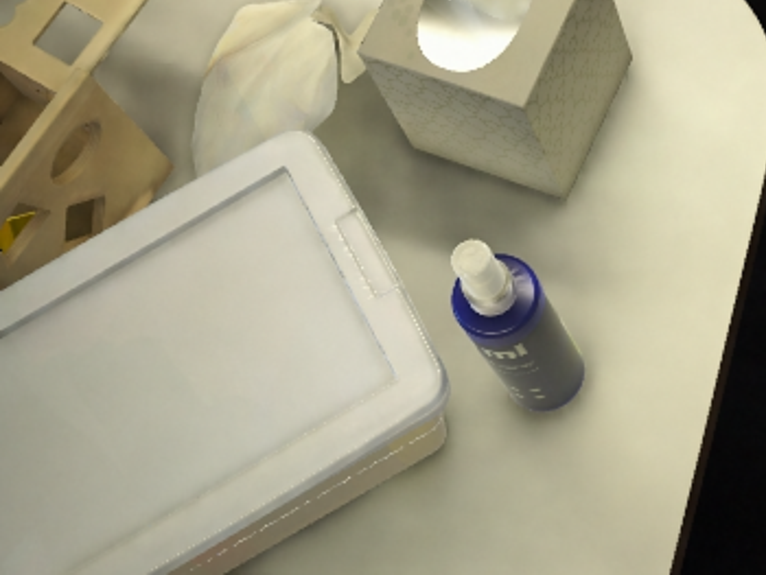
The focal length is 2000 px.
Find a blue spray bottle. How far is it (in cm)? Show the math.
Location: (506, 344)
Endpoints: (485, 359), (555, 311)
Apparent span = √((555 − 485)² + (359 − 311)²) = 85 px
Actual span ≈ 4.8 cm
Depth = focal length × actual span / apparent span = 2000 × 4.8 / 85 = 112.9 cm
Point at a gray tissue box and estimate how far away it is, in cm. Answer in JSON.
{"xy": [493, 81], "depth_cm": 116.8}
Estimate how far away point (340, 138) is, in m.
1.32
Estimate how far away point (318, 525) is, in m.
1.21
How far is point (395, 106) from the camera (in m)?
1.25
